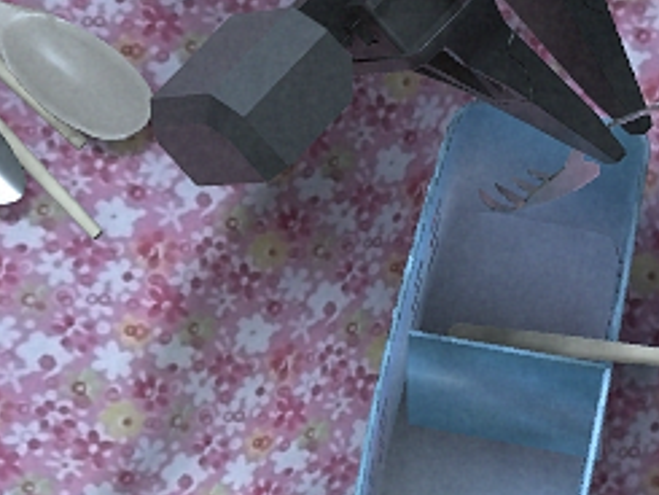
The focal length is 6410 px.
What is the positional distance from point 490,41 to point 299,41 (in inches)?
2.44

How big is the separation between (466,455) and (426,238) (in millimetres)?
92

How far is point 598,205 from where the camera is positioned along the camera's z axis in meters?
1.950

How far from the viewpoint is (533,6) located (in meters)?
1.754

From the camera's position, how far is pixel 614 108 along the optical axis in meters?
1.756

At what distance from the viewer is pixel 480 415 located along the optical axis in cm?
193.5

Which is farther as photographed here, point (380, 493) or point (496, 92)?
point (380, 493)

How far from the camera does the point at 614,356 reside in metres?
1.831

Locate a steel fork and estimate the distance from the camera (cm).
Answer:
(574,178), 180.7 cm

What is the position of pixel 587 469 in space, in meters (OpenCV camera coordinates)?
(0.074, 0.064, 1.841)

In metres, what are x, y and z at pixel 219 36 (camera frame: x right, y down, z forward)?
(-0.030, -0.057, 1.727)

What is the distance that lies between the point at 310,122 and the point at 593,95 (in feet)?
0.349

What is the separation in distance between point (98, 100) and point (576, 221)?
0.155 meters

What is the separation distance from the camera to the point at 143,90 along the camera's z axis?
6.523 ft

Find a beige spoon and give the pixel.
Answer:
[84, 87]

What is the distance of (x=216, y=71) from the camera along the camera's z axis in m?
1.699

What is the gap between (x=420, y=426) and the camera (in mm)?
1956

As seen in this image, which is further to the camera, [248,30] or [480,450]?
[480,450]
